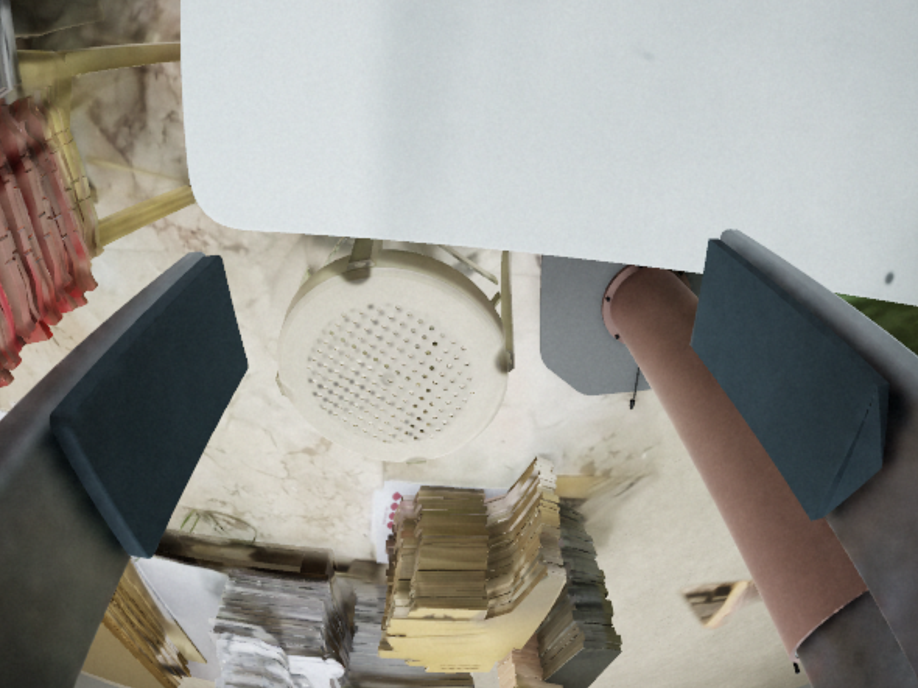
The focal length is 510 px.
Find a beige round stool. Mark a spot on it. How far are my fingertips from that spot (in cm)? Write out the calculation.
Where the fingertips would meet: at (468, 301), depth ≈ 8.1 cm
Beige round stool: at (461, 316), depth ≈ 61.6 cm
Ahead = object depth − fingertip depth = 61.6 − 8.1 = 53.5 cm
Right of the fingertips ≈ -0.4 cm
Down from the fingertips ≈ 0.8 cm
Distance = √(ahead² + right² + down²) = √(53.5² + (-0.4)² + 0.8²) = 53.5 cm
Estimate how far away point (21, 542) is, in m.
0.030
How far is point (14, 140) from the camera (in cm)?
39.3
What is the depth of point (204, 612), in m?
1.464
